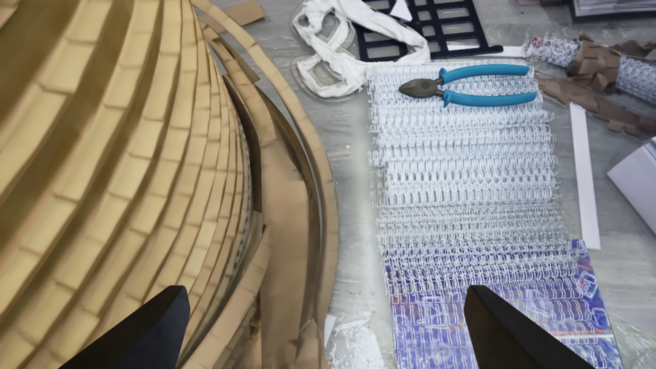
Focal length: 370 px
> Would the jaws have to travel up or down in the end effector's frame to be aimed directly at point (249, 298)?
Shift down.
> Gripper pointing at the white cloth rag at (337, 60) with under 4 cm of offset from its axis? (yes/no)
yes
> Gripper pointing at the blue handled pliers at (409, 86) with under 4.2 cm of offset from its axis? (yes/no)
no
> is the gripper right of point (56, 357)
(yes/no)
yes
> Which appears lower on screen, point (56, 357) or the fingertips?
In the photo, point (56, 357) appears lower than the fingertips.
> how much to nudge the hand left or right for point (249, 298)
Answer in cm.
I'd say 5.2 cm left.
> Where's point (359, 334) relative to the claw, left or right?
Right, no doubt.
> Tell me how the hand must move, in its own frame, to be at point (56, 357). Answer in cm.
In gripper coordinates, the offset from the fingertips to point (56, 357) is 9.9 cm left, 4.1 cm down and 1.4 cm forward.
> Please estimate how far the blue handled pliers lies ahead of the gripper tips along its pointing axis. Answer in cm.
Estimated 34.2 cm.
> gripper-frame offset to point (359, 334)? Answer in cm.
Shift 3.0 cm right, 21.2 cm down and 17.9 cm forward.
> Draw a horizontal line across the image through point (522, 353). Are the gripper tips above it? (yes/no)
Yes.
